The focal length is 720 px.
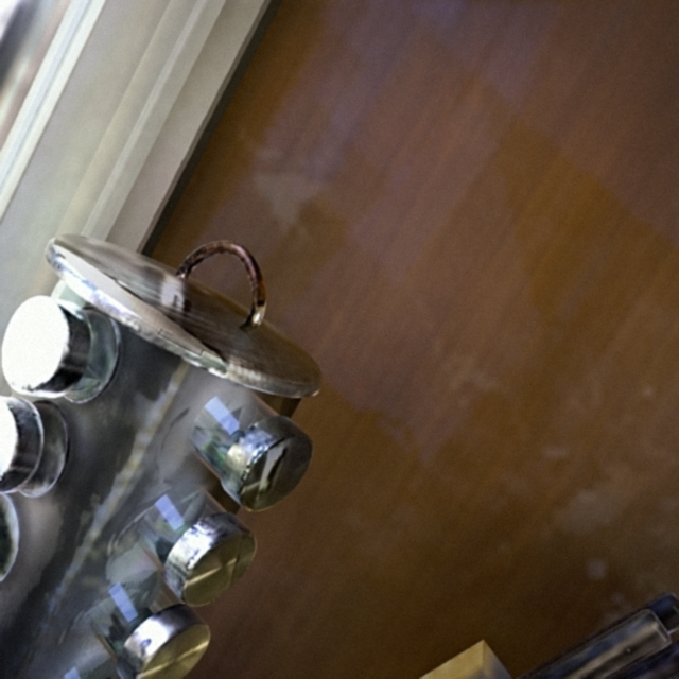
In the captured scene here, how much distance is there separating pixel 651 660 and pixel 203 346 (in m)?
0.32

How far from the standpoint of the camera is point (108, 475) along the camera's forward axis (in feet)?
1.13

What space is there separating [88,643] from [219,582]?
0.09m

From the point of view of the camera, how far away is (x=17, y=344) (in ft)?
1.11

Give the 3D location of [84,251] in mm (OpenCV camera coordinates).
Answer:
(-130, -45, 368)

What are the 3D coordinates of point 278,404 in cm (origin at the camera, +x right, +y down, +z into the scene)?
(-3.4, 3.6, 39.9)

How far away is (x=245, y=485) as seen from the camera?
0.33 metres

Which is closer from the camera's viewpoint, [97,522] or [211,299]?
[97,522]

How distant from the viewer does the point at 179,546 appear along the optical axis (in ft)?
1.13

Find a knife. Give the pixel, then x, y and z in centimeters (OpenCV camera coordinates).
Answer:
[620,641], at (14.9, 16.0, 38.2)

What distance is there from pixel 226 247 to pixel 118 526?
15.5 cm

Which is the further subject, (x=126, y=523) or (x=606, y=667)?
(x=606, y=667)

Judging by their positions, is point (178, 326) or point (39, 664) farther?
point (39, 664)

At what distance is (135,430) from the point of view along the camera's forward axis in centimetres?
34.0

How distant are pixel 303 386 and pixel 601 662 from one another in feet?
0.71

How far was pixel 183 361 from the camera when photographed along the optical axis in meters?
0.33

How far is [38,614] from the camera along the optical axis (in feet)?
1.16

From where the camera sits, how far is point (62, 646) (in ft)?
1.21
